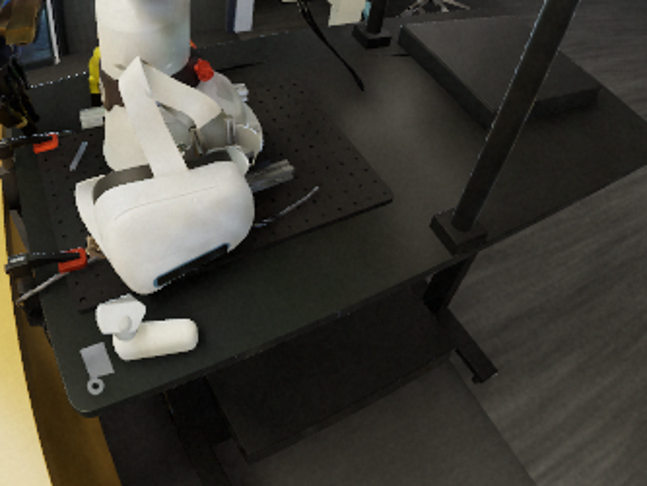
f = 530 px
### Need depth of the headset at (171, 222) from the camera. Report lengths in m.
0.54

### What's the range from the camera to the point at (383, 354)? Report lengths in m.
1.52

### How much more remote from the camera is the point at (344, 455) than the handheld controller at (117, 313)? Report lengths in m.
0.99

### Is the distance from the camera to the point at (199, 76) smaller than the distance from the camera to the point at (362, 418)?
yes

